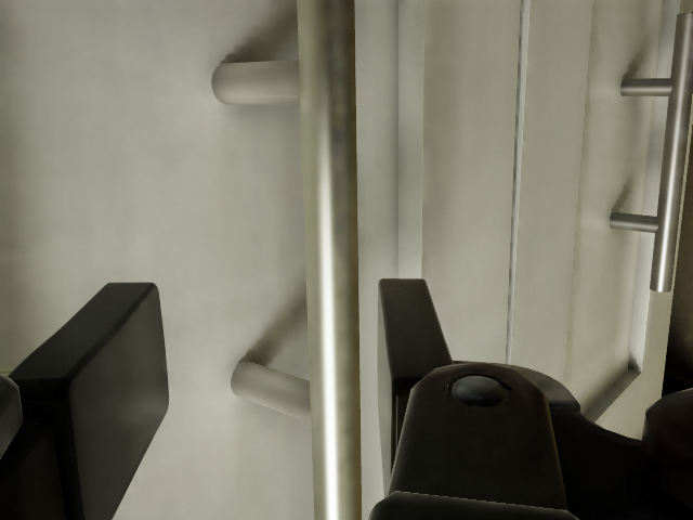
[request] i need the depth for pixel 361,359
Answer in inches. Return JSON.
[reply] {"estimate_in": 9.0}
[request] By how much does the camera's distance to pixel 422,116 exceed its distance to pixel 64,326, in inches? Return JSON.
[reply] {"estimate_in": 5.3}
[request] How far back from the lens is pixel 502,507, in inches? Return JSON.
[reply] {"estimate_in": 1.5}
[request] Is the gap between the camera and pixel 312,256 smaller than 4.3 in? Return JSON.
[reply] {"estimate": false}
